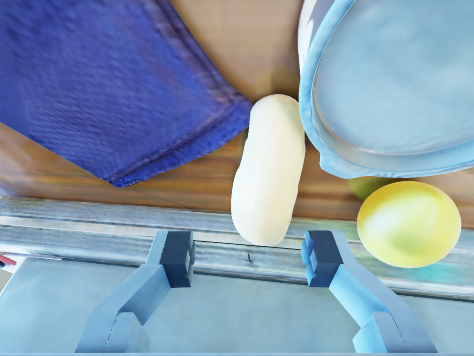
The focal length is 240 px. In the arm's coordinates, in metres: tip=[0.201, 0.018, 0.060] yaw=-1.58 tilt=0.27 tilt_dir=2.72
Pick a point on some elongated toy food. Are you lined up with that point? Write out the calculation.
Elongated toy food: pixel (252, 195)
Where the gripper would land: (250, 217)
Error right in the image ≈ 0.000 m
Error up in the image ≈ 0.015 m
Image right, in the arm's axes = (cos(yaw), sin(yaw)) = (cos(-1.58), sin(-1.58)) = (-0.009, -1.000)
Image up, in the arm's axes = (-sin(yaw), cos(yaw)) = (1.000, -0.009)
Move = error right * image right + error up * image up = 0.000 * (-0.009, -1.000) + 0.015 * (1.000, -0.009) = (0.015, 0.000) m
Target = tip + move = (0.201, 0.018) + (0.015, 0.000) = (0.216, 0.018) m
Distance to move = sqrt(0.015^2 + 0.000^2) = 0.015 m
Lined up (within 0.02 m)? 0.015 < 0.02, so yes
